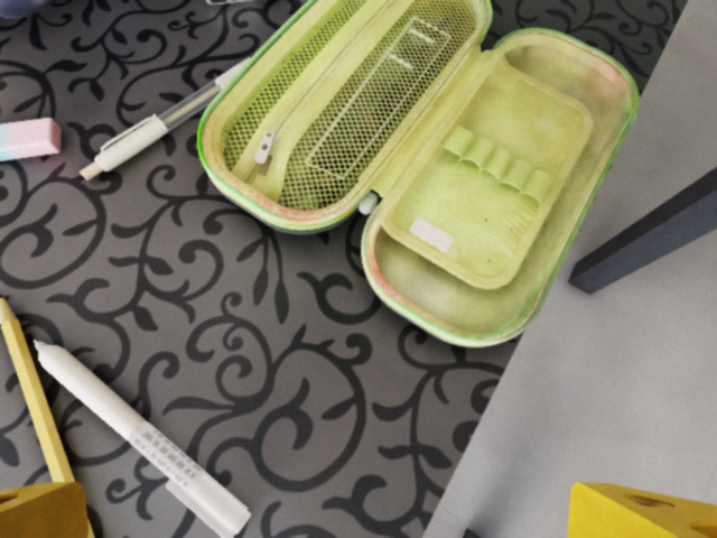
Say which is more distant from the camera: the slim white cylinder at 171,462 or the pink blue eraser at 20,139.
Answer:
The pink blue eraser.
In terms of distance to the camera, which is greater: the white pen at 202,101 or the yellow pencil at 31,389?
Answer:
The white pen.
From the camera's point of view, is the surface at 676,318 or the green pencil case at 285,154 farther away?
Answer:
The surface at 676,318.
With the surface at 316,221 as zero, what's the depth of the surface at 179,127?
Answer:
Around 5.3 cm.
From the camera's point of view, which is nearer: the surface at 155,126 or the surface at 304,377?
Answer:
The surface at 304,377.
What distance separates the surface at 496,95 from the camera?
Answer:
Around 27.7 cm.
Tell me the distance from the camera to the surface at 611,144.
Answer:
Around 25.7 cm.
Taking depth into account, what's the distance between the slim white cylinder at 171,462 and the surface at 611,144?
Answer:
Around 30.0 cm.
